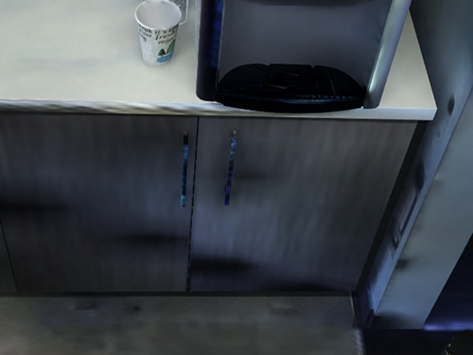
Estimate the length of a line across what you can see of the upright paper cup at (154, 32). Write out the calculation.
Physical size ≈ 7.6 cm
Edges: (139, 36), (178, 28)
Apparent size = sqrt((178 - 139)^2 + (36 - 28)^2) = 40 px
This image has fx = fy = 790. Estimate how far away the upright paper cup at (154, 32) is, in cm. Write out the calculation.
Depth = focal length * physical size / apparent size = 790 * 7.6 / 40 = 150.1 cm
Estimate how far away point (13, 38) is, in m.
1.60
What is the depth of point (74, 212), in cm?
178.9
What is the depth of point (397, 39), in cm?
142.8
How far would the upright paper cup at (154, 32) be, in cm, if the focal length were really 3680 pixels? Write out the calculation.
Depth = focal length * physical size / apparent size = 3680 * 7.6 / 40 = 699.2 cm
